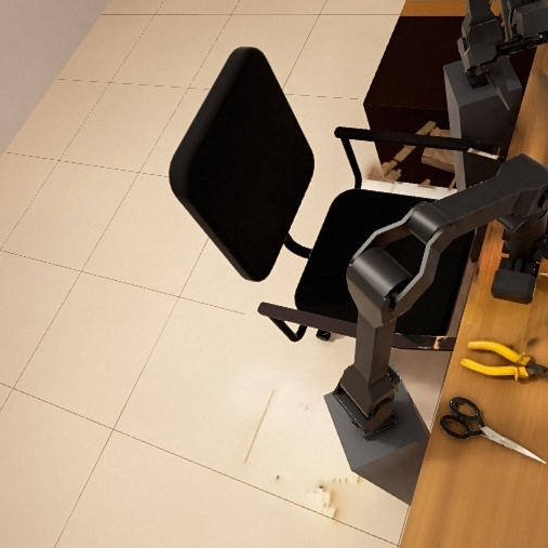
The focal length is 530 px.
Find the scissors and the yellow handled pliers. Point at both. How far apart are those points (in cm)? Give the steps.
Scissors: at (477, 409), depth ≈ 86.3 cm
Yellow handled pliers: at (510, 371), depth ≈ 86.6 cm
Offset across the image ≈ 8.3 cm
Depth offset = 86.6 - 86.3 = 0.3 cm
Straight-line distance = √(offset across the image² + depth offset²) = √(8.3² + 0.3²) = 8.3 cm
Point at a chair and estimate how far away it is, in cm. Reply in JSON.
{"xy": [254, 135], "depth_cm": 112.5}
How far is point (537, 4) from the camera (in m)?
0.716
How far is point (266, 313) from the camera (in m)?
1.184
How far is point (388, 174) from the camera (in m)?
2.027
